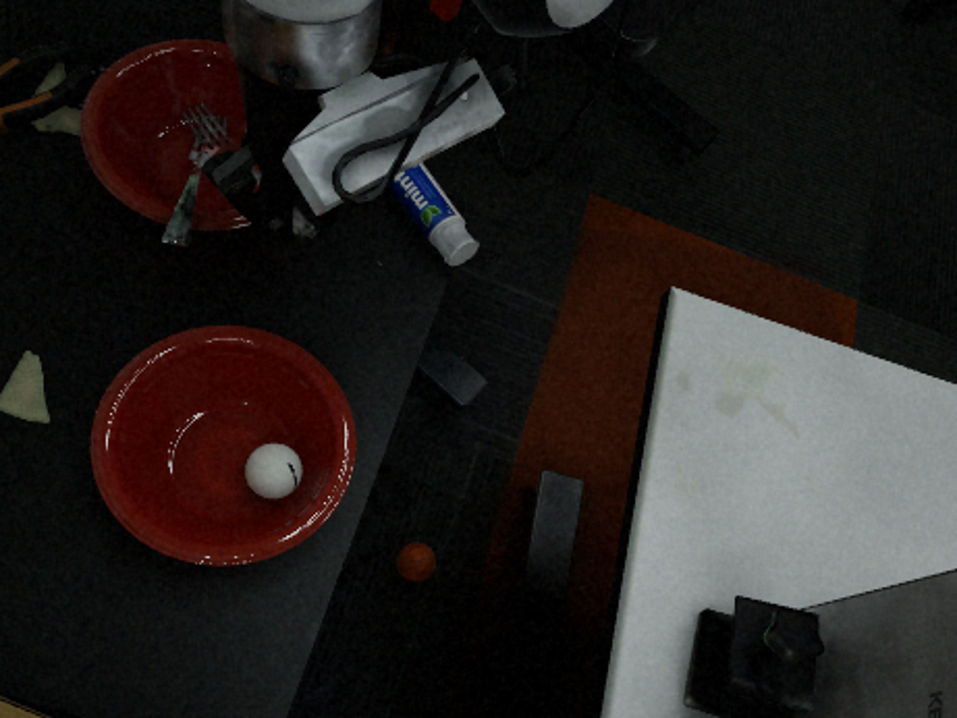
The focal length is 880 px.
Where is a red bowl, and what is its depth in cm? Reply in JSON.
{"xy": [198, 505], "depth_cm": 63.8}
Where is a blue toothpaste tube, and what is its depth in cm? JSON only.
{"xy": [436, 214], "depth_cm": 73.5}
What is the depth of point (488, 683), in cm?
137.8
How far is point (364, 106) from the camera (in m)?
0.494
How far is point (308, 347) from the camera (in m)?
0.703
